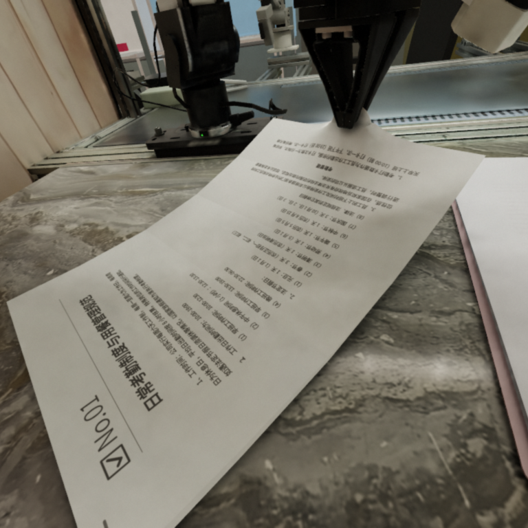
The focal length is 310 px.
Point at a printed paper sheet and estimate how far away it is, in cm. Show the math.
Pixel: (210, 324)
Edges: (54, 453), (369, 118)
Apparent size = √((369 - 54)² + (453 - 118)²) = 460 px
Real size ≈ 29.6 cm
Distance from the camera = focal length × real size / apparent size = 310 × 29.6 / 460 = 19.9 cm
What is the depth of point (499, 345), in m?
0.157
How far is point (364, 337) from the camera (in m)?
0.174
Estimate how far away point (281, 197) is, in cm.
26.2
